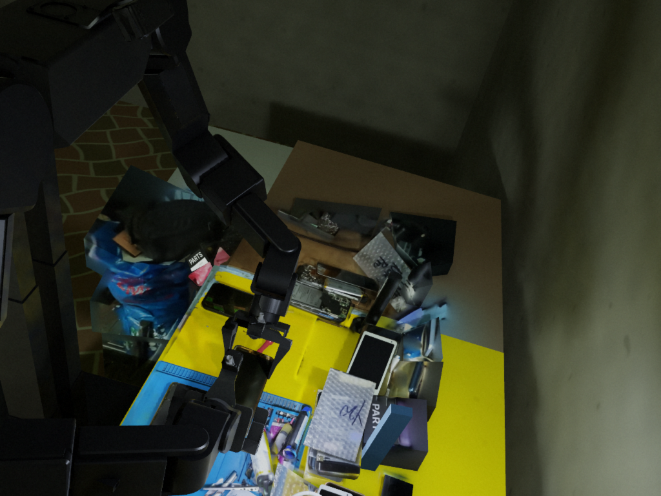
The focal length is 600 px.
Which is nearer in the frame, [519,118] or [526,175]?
[526,175]

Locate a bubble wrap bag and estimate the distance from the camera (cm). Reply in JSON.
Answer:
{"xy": [332, 416], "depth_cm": 107.0}

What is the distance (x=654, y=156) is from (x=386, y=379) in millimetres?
632

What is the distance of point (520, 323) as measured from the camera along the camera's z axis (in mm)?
1489

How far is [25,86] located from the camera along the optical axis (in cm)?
58.3

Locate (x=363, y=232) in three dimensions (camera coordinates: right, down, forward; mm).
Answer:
(89, -42, 1592)

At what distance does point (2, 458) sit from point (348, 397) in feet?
2.04

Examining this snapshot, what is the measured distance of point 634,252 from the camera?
1.02m

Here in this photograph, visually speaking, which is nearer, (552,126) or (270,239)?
(270,239)

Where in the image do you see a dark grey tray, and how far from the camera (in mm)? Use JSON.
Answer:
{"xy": [320, 213], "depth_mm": 1616}

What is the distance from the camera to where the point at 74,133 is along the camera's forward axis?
705 millimetres

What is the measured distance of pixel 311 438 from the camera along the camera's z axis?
102.5cm

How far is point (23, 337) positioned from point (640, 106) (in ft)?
3.94

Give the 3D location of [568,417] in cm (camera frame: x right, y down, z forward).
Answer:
(44.2, 31.5, 110.6)

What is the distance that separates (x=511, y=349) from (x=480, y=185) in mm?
986

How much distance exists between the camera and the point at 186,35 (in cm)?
94.7

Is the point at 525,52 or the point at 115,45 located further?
the point at 525,52

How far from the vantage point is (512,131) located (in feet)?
6.79

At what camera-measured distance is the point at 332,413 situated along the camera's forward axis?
1.08 meters
